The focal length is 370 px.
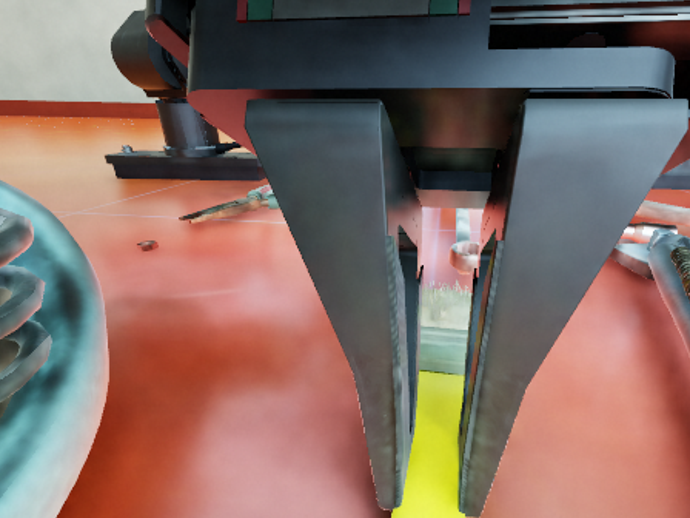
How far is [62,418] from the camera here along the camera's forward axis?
2.86 inches

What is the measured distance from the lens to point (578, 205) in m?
0.046

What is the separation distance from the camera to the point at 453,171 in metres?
0.096

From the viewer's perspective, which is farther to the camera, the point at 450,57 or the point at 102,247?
the point at 102,247

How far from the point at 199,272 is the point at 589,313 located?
20.6 cm

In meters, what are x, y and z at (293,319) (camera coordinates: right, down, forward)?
(-0.019, 0.029, 0.166)

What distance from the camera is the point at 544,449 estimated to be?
8.8 cm

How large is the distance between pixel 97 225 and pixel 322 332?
25.0 centimetres

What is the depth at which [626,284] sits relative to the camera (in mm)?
176

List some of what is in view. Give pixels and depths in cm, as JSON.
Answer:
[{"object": "green handled pliers", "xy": [239, 207], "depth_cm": 33.6}]

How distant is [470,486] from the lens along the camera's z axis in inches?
2.56

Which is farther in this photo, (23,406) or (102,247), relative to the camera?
(102,247)

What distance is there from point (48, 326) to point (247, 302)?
9.9 centimetres

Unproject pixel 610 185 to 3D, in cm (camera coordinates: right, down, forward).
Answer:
(3.6, -0.9, 4.5)

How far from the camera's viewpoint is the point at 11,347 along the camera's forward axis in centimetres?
9.0

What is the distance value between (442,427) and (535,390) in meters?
0.044

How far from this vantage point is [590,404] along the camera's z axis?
0.100 metres

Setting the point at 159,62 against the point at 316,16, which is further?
the point at 159,62
